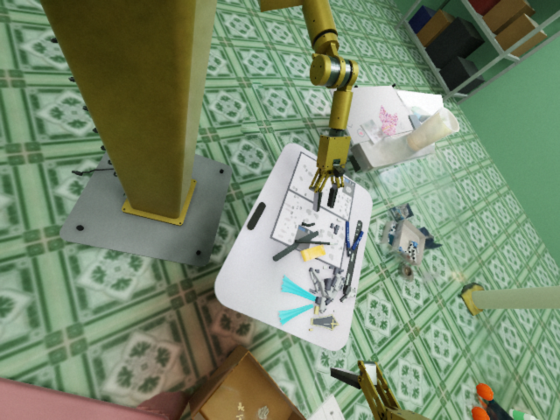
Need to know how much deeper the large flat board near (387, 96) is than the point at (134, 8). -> My estimate is 110.7 cm.
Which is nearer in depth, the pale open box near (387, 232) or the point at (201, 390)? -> The point at (201, 390) is closest.
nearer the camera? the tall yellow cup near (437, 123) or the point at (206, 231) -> I'd say the point at (206, 231).
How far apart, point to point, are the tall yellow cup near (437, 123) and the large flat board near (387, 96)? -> They're about 36.7 cm apart.
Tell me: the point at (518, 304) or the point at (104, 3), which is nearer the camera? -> It's the point at (104, 3).
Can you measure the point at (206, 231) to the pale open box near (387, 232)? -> Close to 94.9 cm.
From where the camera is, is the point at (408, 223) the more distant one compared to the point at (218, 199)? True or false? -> True
